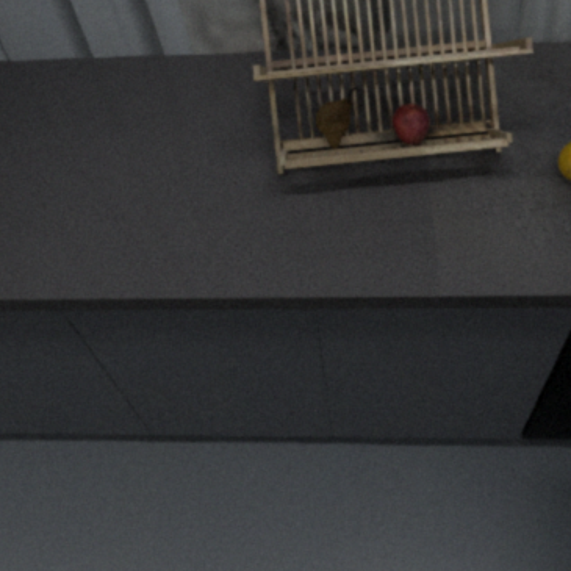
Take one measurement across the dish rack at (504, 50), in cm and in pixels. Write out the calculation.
Physical span ≈ 44.8 cm
Edges: (253, 69), (531, 41)
Span in pixels = √((531 − 253)² + (69 − 41)²) = 279 px
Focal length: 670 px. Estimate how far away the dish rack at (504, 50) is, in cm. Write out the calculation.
Distance = focal length × physical span / span in pixels = 670 × 44.8 / 279 = 107.6 cm
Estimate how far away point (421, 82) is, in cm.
124.0
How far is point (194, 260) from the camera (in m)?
1.16
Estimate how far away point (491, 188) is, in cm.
120.8
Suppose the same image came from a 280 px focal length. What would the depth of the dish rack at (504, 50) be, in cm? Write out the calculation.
Distance = focal length × physical span / span in pixels = 280 × 44.8 / 279 = 45.0 cm
